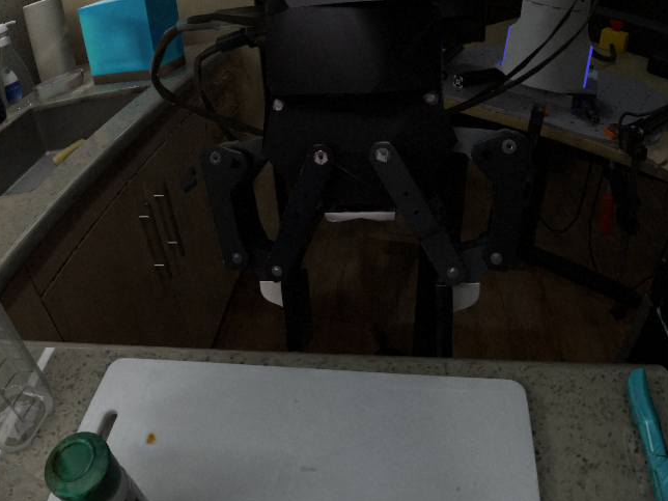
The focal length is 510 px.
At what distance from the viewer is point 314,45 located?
18.0 cm

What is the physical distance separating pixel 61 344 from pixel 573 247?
1976mm

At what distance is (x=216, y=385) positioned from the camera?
0.404 m

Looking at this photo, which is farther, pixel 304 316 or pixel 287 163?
pixel 304 316

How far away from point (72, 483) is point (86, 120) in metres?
1.297

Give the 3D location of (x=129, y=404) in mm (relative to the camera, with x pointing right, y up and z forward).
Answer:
(-174, -122, 393)

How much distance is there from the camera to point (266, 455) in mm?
347

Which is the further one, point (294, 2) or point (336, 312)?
point (336, 312)

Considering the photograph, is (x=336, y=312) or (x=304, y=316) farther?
(x=336, y=312)

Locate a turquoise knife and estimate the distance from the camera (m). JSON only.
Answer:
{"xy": [638, 391], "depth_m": 0.362}

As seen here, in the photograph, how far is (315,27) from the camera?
6.98 inches

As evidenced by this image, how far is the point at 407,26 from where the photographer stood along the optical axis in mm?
181

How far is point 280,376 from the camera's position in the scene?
0.409 m

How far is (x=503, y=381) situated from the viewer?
0.389 m

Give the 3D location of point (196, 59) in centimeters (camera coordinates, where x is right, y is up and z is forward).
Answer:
(-8.5, 12.1, 30.0)

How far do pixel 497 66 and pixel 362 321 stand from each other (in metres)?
1.028

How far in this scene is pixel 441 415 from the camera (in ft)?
1.202

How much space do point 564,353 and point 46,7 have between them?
76.37 inches
